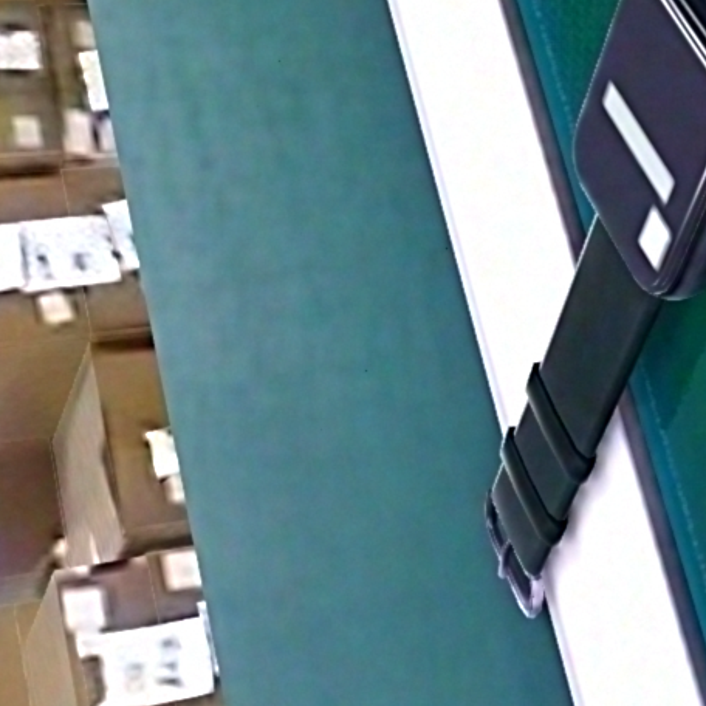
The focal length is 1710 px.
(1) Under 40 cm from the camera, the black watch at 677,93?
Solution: Yes.
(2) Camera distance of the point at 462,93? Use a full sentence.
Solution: Relative to the camera, the point at 462,93 sits at a depth of 31.8 cm.
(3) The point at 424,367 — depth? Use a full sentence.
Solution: Along the camera's viewing axis, the point at 424,367 is 35.6 cm out.
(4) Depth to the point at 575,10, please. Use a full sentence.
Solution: From the lens, the point at 575,10 is about 28.1 cm away.
